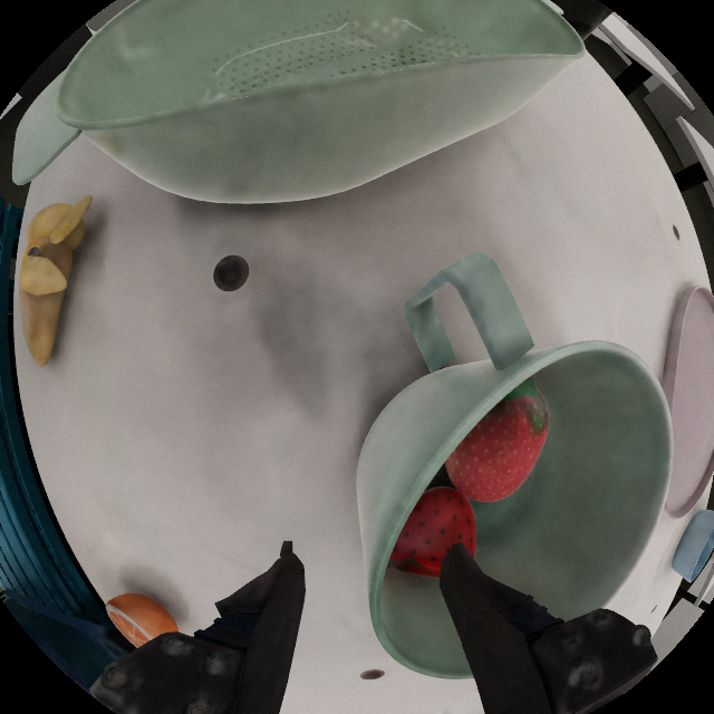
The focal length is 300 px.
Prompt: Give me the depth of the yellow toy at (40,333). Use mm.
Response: It's roughly 103 mm from the lens.

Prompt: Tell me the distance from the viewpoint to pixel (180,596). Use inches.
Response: About 5.0 in.

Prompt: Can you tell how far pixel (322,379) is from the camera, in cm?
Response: Looks like 13.8 cm.

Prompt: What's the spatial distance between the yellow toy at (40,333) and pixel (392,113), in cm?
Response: Close to 20.8 cm.

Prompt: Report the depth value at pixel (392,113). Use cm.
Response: Its depth is about 6.1 cm.

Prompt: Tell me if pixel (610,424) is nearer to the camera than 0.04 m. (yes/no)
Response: no

